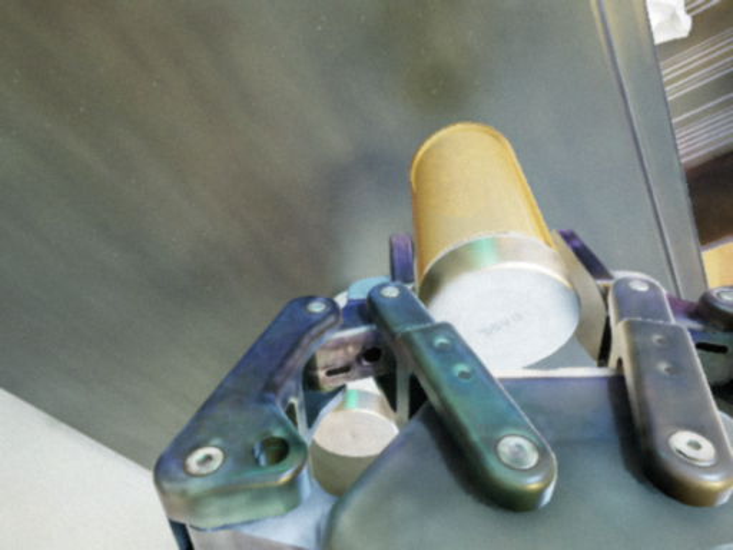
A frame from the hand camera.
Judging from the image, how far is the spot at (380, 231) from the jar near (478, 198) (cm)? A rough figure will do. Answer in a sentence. From the spot at (380, 231) to the jar near (478, 198) it is 13 cm.
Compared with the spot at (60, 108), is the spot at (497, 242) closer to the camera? yes
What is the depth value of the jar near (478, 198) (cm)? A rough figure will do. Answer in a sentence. From the lens, the jar near (478, 198) is about 15 cm away.
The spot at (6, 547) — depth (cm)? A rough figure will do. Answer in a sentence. The estimated depth of the spot at (6, 547) from the camera is 36 cm.
